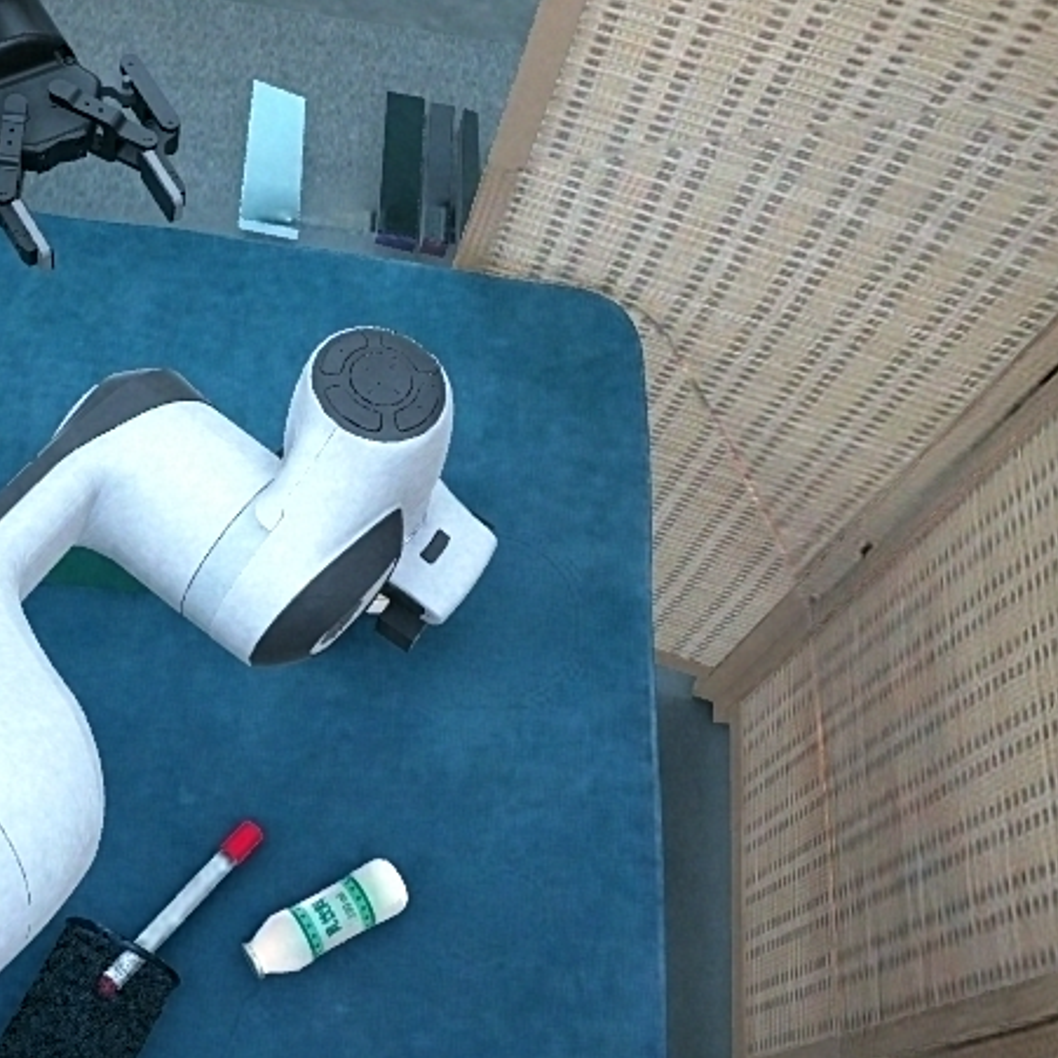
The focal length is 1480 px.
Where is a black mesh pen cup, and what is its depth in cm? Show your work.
Pixel: (163, 981)
Edges: (30, 988), (140, 1048)
Size in pixels = √((140 − 30)² + (1048 − 988)²) = 125 px
Real size ≈ 7.6 cm
Depth = focal length × real size / size in pixels = 1480 × 7.6 / 125 = 90.0 cm
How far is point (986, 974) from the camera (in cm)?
117.3
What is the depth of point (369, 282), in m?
1.237
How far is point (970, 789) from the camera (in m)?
1.244
